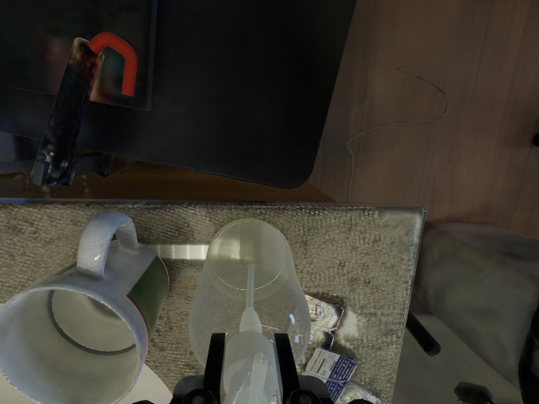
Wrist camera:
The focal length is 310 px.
Quick check: fingertips to the mug, along the approach axis, how far? Round it. Tell me briefly.
About 3in.

On which side, left or right, of the fingers is the mug? Tell me briefly.
The mug? left.

